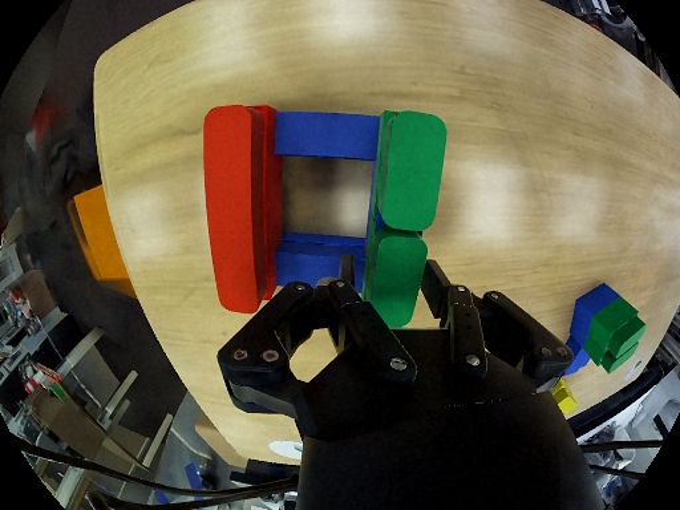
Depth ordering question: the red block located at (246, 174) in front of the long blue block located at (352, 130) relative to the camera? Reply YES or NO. YES
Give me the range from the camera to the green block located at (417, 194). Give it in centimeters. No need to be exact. Its depth is about 12cm.
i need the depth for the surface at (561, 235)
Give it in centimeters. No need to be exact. Maybe 20cm.
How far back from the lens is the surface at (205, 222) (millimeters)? I'd estimate 213mm.
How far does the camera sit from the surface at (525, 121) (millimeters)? That's 162mm.
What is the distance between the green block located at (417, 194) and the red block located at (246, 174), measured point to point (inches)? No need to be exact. My estimate is 3in.
